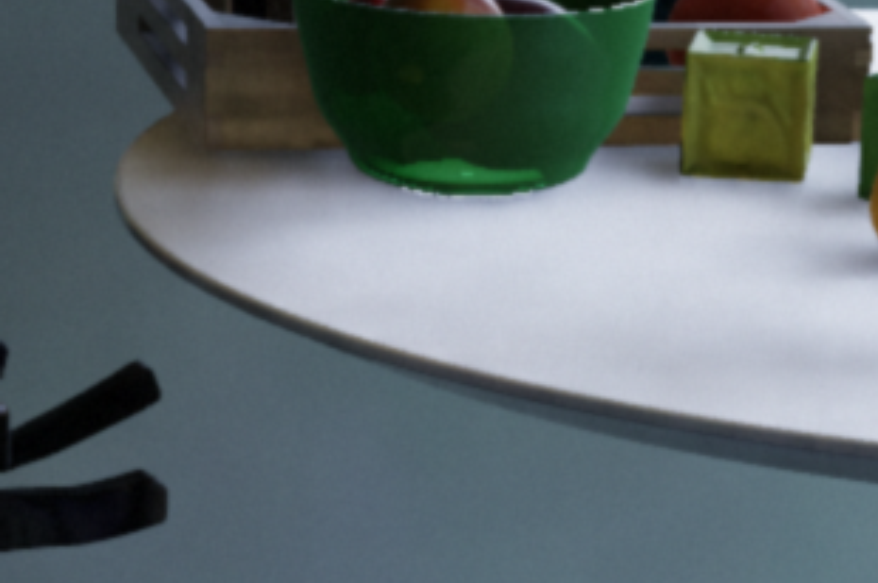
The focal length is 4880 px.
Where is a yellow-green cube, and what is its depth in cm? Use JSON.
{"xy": [726, 97], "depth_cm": 209.7}
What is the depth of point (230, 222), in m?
1.977
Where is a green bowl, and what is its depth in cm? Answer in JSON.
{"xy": [446, 86], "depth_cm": 198.9}
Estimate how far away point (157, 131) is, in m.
2.144
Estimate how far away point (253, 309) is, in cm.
185.0
